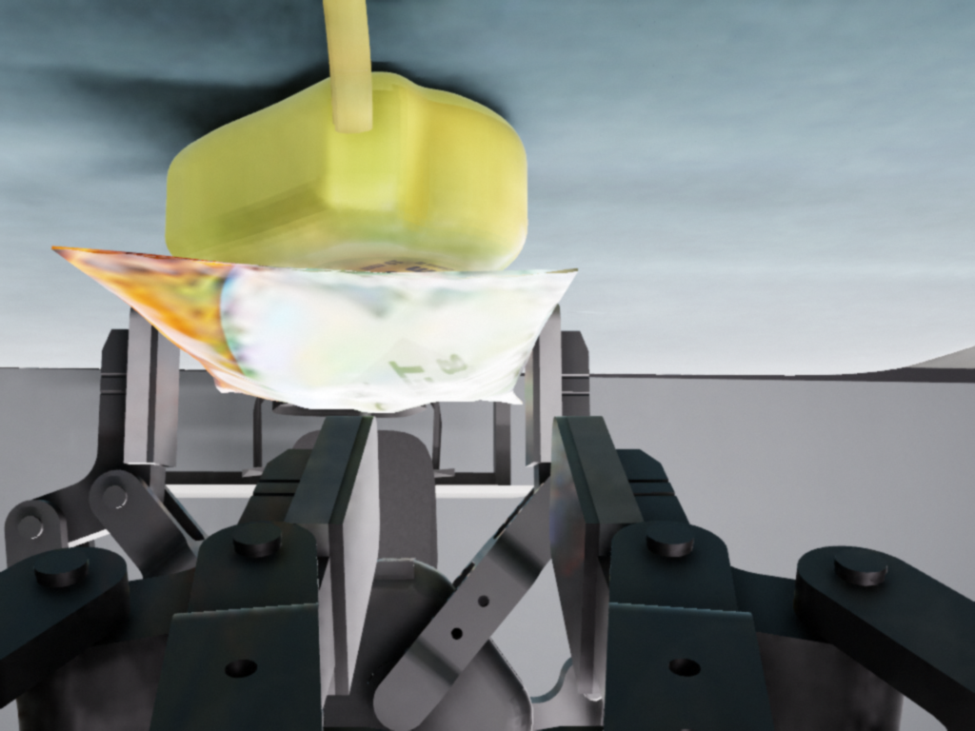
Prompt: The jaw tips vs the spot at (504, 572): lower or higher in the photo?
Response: higher

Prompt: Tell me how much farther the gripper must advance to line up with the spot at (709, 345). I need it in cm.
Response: 41.3 cm

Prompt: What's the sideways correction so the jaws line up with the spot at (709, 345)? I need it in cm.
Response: right 12.8 cm

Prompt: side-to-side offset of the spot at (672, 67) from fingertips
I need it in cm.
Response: right 4.3 cm

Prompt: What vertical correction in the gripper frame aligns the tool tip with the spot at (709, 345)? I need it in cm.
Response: down 10.6 cm

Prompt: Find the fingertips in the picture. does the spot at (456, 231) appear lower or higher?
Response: higher

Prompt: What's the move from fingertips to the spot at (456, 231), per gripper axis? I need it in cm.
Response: left 0.2 cm / up 2.0 cm / forward 8.6 cm

